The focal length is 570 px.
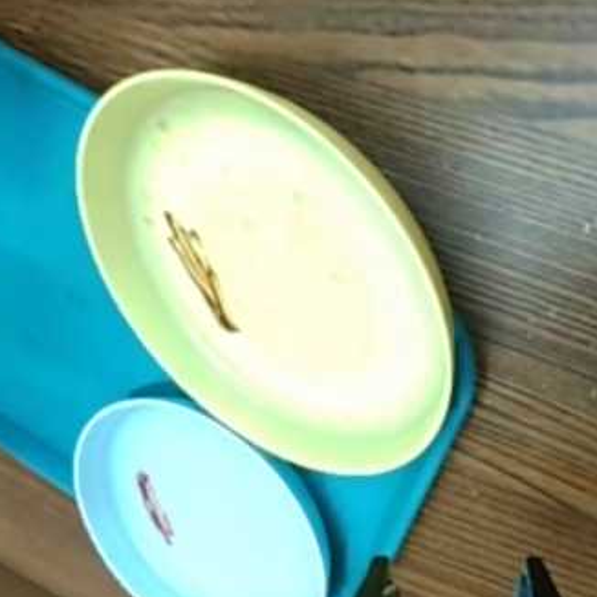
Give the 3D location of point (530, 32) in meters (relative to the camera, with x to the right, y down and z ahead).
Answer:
(0.078, -0.086, 0.178)

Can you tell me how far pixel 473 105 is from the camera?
198mm

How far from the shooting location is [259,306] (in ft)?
0.92

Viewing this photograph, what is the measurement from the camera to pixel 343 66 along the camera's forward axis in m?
0.23

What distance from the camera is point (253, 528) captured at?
0.36 metres

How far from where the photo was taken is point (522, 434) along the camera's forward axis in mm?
234

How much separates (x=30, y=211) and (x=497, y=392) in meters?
0.28

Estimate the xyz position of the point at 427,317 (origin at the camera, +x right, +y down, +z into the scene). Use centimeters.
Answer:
(5.4, 0.8, 21.7)

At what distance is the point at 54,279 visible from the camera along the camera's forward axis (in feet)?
1.28

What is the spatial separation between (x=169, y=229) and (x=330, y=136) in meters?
0.13

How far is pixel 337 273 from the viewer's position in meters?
0.24

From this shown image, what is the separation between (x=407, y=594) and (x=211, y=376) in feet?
0.57

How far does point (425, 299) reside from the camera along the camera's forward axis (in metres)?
0.21
